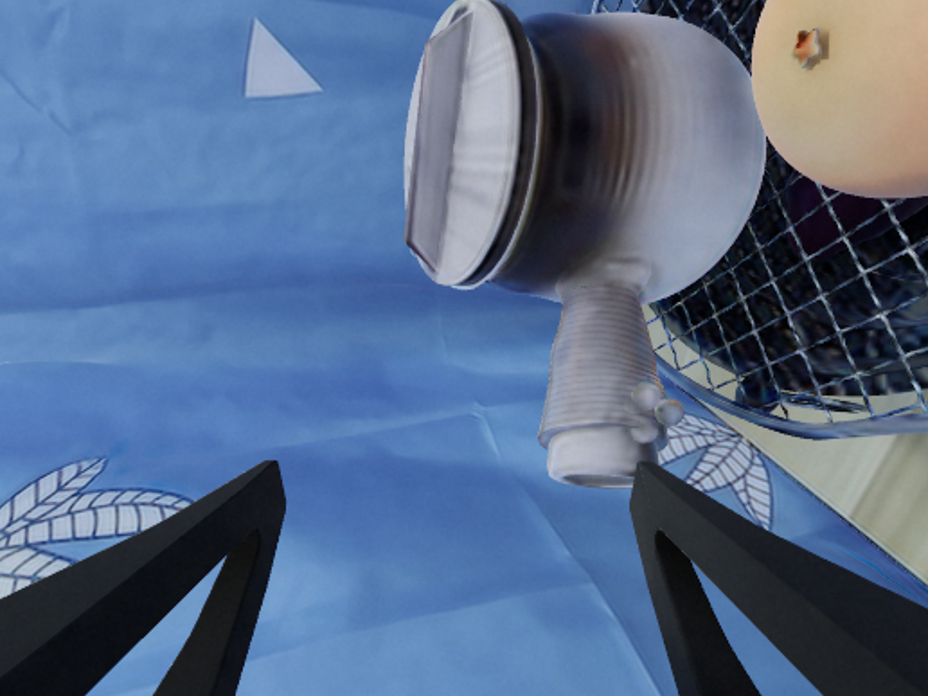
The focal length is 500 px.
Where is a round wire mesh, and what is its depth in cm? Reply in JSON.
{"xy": [837, 430], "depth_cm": 16.6}
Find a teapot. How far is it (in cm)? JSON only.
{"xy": [666, 107], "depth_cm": 16.2}
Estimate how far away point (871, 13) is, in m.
0.098
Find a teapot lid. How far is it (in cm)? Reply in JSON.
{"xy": [457, 218], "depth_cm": 17.9}
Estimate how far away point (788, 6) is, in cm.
11.4
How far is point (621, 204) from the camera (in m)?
0.166
